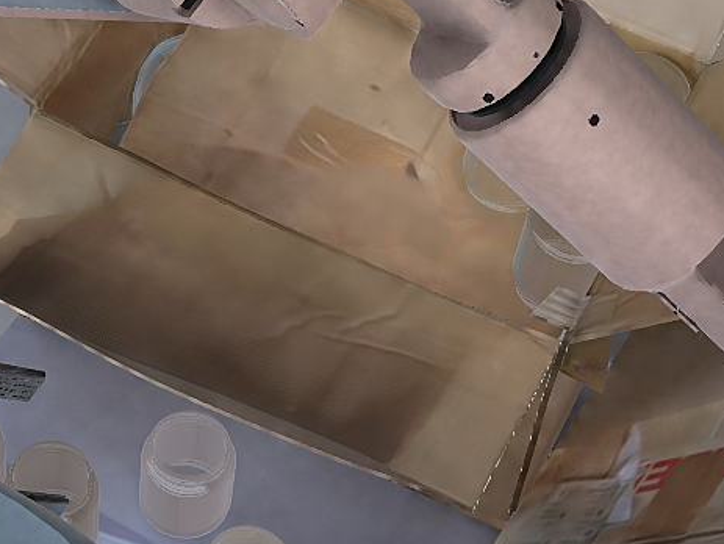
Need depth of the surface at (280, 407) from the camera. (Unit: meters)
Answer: approx. 1.14 m
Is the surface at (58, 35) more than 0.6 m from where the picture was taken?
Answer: yes
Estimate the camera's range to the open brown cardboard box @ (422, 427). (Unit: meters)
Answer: approx. 1.15 m
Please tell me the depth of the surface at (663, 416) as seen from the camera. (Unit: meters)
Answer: approx. 1.30 m
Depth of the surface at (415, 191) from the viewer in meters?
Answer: approx. 1.35 m
